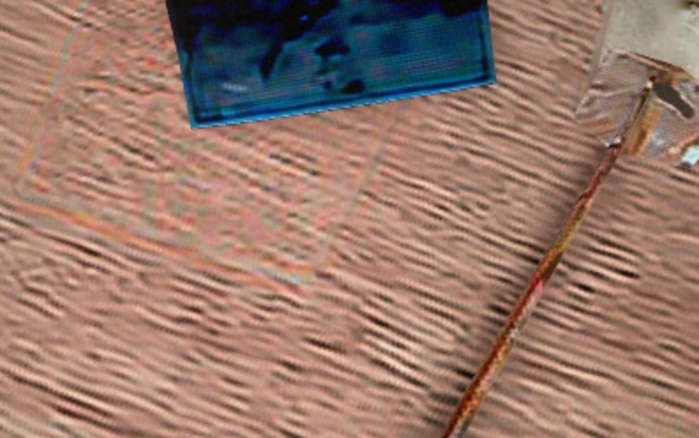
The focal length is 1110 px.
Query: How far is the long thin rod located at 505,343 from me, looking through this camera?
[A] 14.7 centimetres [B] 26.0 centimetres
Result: [B] 26.0 centimetres
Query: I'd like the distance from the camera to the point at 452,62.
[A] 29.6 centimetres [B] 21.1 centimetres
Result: [A] 29.6 centimetres
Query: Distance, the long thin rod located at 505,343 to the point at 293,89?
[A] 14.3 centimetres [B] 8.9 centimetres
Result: [B] 8.9 centimetres
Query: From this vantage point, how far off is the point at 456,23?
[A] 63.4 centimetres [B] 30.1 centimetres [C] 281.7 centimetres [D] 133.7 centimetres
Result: [B] 30.1 centimetres
